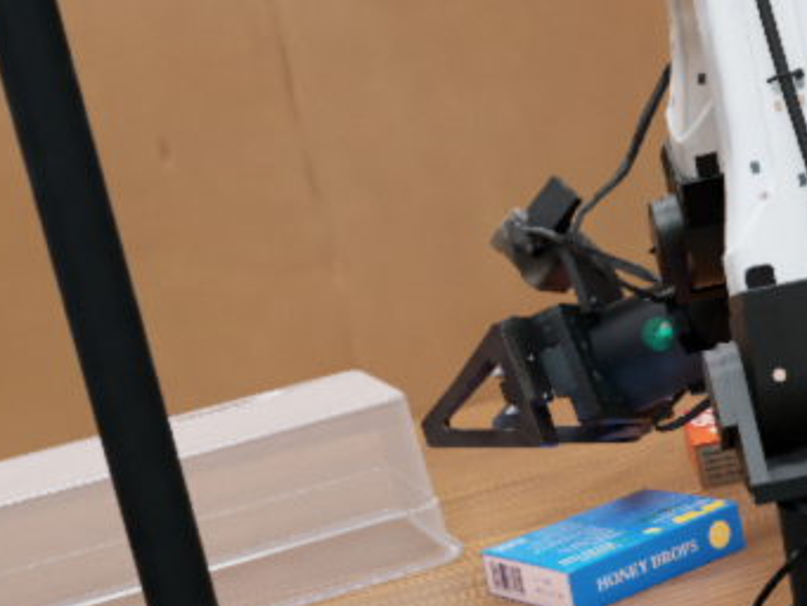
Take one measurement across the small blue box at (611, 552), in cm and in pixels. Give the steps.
True size ≈ 13.5 cm
Edges: (499, 596), (738, 503)
Size in the image = √((738 - 499)² + (596 - 503)²) = 256 px
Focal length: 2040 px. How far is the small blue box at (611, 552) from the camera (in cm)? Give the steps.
Distance = focal length · true size / size in the image = 2040 · 13.5 / 256 = 107.6 cm
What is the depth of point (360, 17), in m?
1.460
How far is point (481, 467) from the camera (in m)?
1.365
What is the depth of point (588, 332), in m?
1.064
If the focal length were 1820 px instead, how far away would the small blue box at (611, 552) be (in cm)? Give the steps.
Distance = focal length · true size / size in the image = 1820 · 13.5 / 256 = 96.0 cm
